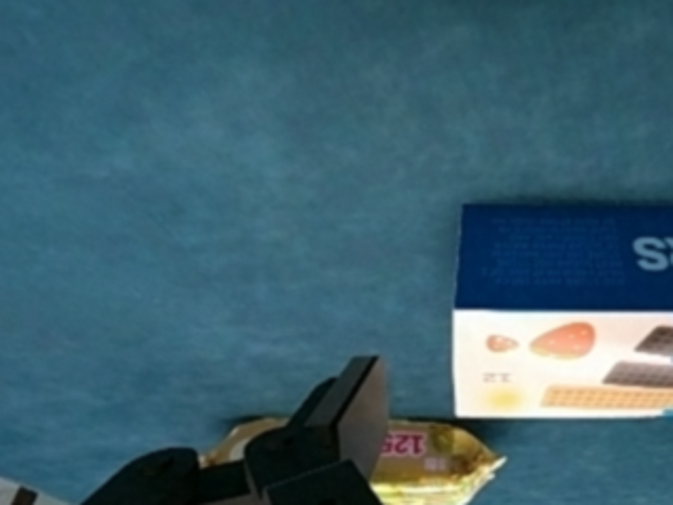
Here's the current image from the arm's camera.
Between the surface at (506, 7) and the surface at (319, 141), the distance is 8.9 cm.
The camera is separated from the surface at (253, 62) by 20.2 cm.
When the surface at (240, 98) and the surface at (383, 211) are compared by distance to the camera, the closer is the surface at (240, 98).
The distance between the lens and the surface at (506, 7) is 16.5 cm.
A straight line from the surface at (213, 177) to the surface at (253, 62) would be 6.3 cm long.
As for the surface at (196, 234) and the surface at (319, 141), the farther away is the surface at (196, 234).
The estimated depth of the surface at (213, 177) from the camera is 25.2 cm.
